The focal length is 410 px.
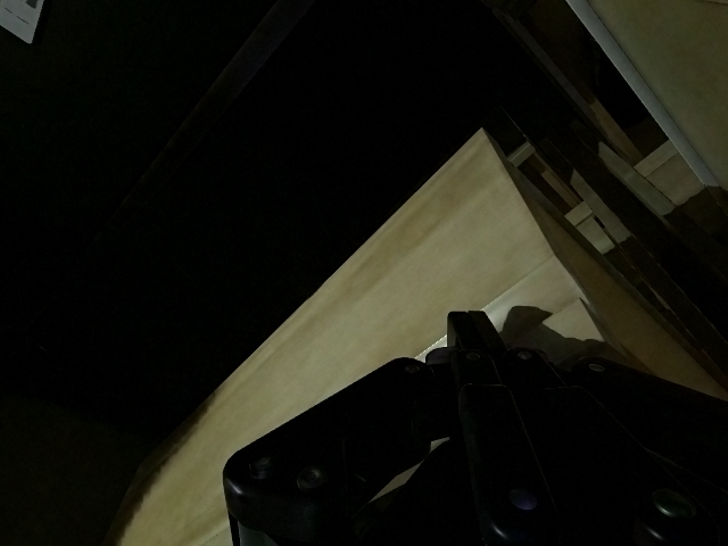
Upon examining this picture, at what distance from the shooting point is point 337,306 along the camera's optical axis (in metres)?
0.319

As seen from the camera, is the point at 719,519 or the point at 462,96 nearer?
the point at 719,519

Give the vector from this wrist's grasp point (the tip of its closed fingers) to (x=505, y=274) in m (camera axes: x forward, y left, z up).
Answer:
(0.016, -0.023, 0.023)

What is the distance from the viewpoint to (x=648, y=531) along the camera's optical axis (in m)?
0.059

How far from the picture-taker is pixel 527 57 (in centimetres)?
73.1

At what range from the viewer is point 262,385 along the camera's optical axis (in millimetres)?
359

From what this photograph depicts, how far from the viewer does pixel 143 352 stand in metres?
1.253

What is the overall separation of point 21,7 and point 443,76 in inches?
24.24

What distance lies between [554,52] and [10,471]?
5.035 ft

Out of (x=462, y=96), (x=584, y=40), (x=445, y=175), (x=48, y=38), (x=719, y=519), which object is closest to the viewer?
(x=719, y=519)

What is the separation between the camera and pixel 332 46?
737mm

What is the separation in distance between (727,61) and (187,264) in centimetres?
107.0

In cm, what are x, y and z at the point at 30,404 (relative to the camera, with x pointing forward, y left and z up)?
(124.3, 94.4, -37.3)

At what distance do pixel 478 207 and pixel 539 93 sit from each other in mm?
676

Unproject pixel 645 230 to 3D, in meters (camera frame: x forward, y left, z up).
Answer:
(0.940, -0.673, 0.102)

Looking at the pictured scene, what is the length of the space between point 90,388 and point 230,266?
28.32 inches

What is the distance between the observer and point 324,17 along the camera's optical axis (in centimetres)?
71.2

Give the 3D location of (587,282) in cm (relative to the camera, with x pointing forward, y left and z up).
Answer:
(22.5, -12.6, -0.5)

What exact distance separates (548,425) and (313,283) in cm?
100.0

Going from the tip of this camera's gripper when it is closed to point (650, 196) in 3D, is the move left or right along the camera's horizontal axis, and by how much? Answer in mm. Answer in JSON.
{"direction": "right", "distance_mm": 359}

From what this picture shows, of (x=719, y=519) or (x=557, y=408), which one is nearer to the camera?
(x=719, y=519)

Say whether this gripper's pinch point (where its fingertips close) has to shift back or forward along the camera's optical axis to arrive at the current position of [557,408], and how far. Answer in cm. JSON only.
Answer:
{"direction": "back", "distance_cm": 7.7}

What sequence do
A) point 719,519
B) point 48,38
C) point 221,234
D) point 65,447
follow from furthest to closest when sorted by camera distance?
point 65,447
point 221,234
point 48,38
point 719,519

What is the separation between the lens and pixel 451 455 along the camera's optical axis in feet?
0.268

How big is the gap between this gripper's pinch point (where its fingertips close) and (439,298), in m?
0.050

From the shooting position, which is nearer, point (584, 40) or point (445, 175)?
point (445, 175)

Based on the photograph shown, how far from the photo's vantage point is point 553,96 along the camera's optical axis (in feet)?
2.522
